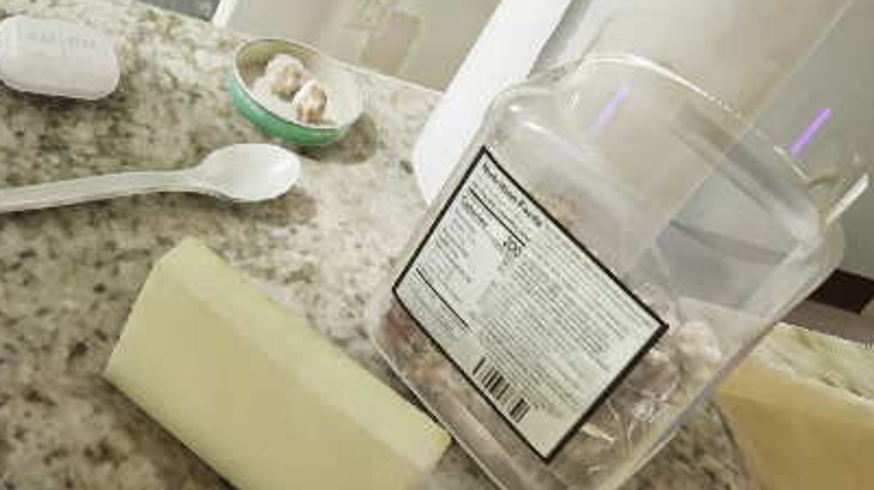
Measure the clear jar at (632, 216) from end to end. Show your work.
Real span ≈ 19.8 cm
Edges: (436, 418), (778, 67)
Apparent span = √((778 − 436)² + (418 − 67)²) = 490 px
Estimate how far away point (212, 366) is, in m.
0.39
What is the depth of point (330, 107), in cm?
61.3
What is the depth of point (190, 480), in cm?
40.0
